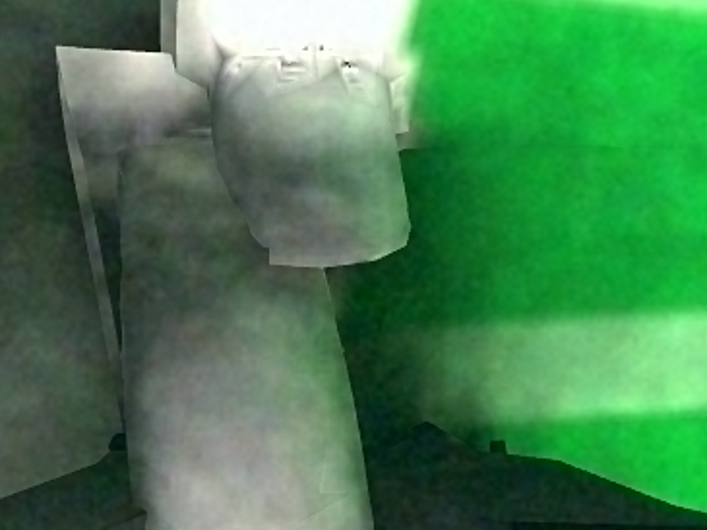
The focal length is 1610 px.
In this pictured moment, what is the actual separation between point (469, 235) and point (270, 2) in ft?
0.06

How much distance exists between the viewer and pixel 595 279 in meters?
0.10

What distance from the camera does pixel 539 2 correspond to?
3.82 inches

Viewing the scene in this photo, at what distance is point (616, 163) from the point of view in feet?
0.34

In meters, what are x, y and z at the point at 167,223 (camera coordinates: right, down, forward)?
(-0.010, -0.002, 0.088)

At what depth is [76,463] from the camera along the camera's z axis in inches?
4.80

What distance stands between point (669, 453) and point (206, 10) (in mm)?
45

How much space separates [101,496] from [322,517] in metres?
0.01

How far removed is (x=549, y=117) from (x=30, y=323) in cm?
4.2

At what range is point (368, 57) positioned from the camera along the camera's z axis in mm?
94

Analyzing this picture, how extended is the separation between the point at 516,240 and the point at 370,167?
0.058 feet

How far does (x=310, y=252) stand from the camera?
8.6 centimetres

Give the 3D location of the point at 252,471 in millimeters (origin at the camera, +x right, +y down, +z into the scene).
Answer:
(-5, 11, 83)

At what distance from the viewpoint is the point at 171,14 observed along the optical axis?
9.5cm

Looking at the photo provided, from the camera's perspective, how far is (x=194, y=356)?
0.276 ft

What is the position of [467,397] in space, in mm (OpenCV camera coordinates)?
(7, 9, 105)

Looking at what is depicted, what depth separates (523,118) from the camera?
99 mm
